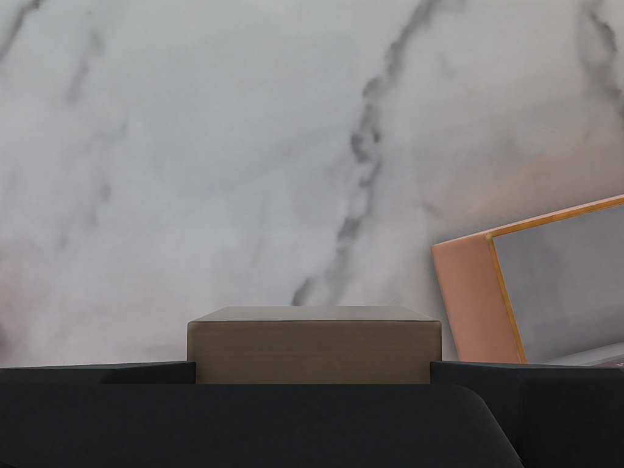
- Depth of point (69,386) from the viewer? Give it in cm. Reply in plain English.
- The camera is 7.7 centimeters from point (69,386).
- Estimate depth: point (411,38). Give it in cm. Reply in plain English.
- 33.6 centimeters, roughly.
- What's the depth of point (233,248) in this frame? Give it in cm. Reply in plain English.
- Roughly 33.0 centimeters.
- Let me know the depth of point (236,189). Give it in cm. Reply in plain English.
- Close to 33.2 centimeters.
- Guess how far point (7,187) is from the lens. Give it in cm. Reply in plain English.
- About 33.4 centimeters.
- What's the z-distance of point (250,31) from the camera? Give it in cm. Reply in plain English.
- I'd say 33.8 centimeters.
